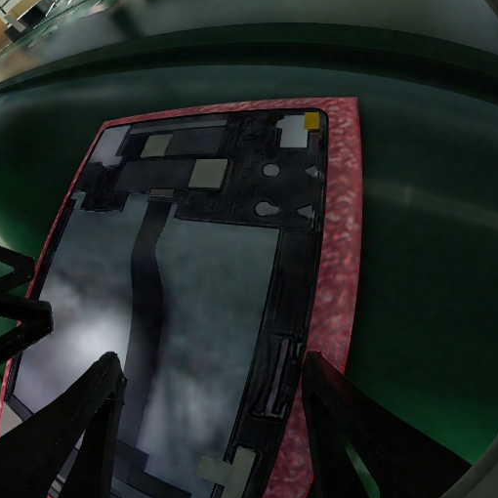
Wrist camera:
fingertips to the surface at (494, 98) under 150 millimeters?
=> No
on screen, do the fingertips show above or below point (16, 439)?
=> Above
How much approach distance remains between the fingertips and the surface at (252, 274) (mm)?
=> 35 millimeters
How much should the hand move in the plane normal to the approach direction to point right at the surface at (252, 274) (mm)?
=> Right by 17 millimeters, up by 16 millimeters
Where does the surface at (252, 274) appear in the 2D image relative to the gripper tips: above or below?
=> Above
